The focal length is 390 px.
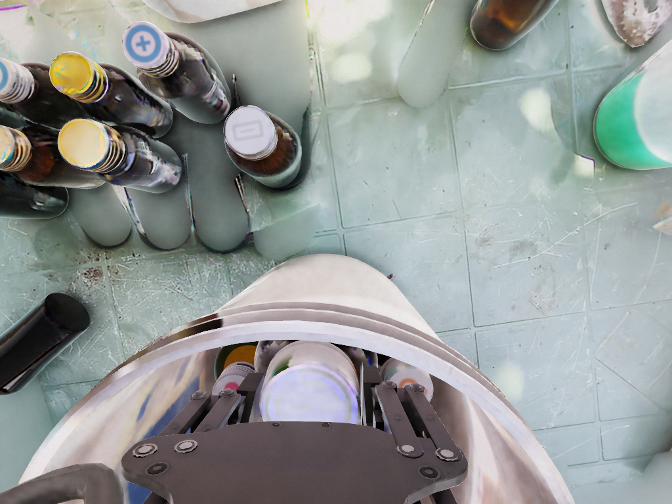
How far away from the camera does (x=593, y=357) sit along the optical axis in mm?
368

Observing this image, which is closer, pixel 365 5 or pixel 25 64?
pixel 25 64

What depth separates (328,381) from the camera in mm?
152

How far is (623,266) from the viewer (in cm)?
36.0

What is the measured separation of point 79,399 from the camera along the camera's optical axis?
0.367 meters

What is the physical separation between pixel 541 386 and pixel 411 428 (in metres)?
0.318

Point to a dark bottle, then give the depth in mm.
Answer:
(37, 341), 314 mm

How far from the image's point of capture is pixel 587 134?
348mm

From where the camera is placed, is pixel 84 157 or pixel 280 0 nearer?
pixel 84 157

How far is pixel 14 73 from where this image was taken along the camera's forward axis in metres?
0.240

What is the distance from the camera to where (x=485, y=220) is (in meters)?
0.355

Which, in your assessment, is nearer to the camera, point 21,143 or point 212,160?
point 21,143

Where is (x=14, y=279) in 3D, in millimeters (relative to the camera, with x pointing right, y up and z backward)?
(-296, -26, -356)

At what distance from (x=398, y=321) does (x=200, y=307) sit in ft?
0.877

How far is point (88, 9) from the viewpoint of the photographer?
13.18 inches

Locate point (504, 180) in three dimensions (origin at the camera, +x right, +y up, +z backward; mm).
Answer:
(154, 65, -351)

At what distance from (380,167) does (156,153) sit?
0.185 m

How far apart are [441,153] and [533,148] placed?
8.3 cm
